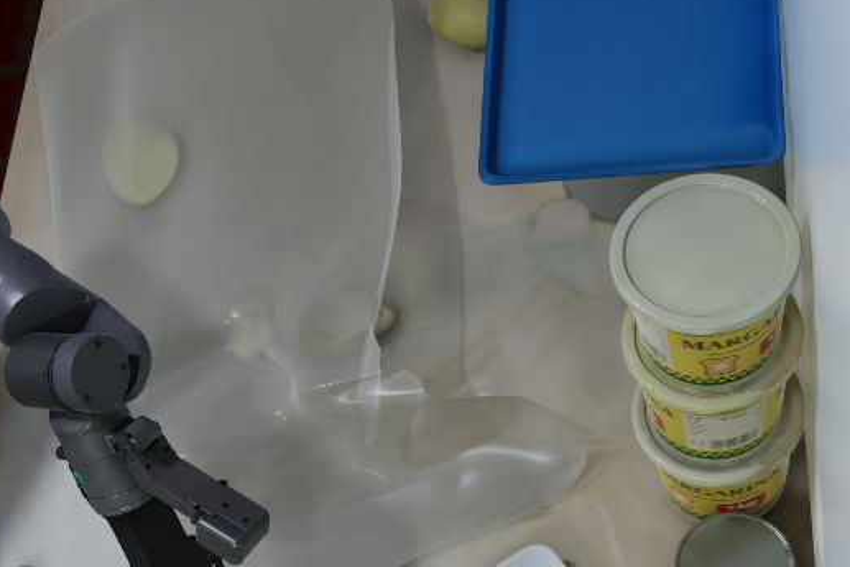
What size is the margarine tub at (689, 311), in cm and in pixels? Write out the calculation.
True span ≈ 16.1 cm
Edge pixels: (668, 379), (730, 176)
Apparent span = √((730 - 668)² + (379 - 176)²) = 212 px
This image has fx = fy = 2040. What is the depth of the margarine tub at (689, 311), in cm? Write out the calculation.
Distance = focal length · true span / apparent span = 2040 · 16.1 / 212 = 154.9 cm
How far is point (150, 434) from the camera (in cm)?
149.2
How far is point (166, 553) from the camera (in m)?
1.568
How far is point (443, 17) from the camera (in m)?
2.052
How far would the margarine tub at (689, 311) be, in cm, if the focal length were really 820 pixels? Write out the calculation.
Distance = focal length · true span / apparent span = 820 · 16.1 / 212 = 62.3 cm
